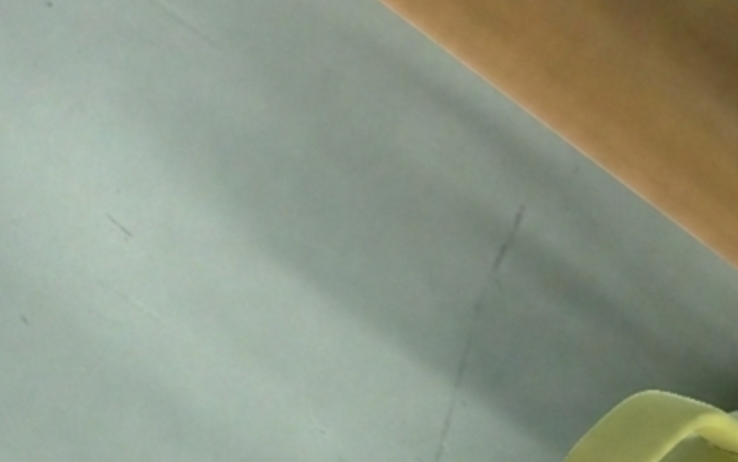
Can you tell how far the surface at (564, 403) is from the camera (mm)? 499 mm
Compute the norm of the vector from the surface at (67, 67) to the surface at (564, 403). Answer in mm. 160 mm
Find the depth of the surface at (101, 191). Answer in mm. 564 mm
